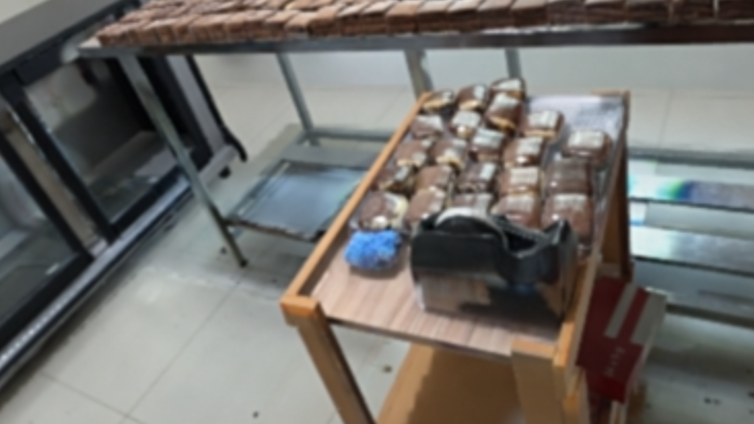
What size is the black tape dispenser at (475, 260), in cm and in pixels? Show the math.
True size ≈ 18.4 cm
Edges: (410, 249), (576, 277)
Size in pixels = √((576 - 410)² + (277 - 249)²) = 168 px
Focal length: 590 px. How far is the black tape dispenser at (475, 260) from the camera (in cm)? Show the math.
Distance = focal length × true size / size in pixels = 590 × 18.4 / 168 = 64.6 cm
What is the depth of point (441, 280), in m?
0.67
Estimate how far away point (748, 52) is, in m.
2.01
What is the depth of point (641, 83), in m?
2.26
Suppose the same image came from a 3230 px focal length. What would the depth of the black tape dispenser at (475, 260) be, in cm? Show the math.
Distance = focal length × true size / size in pixels = 3230 × 18.4 / 168 = 353.8 cm
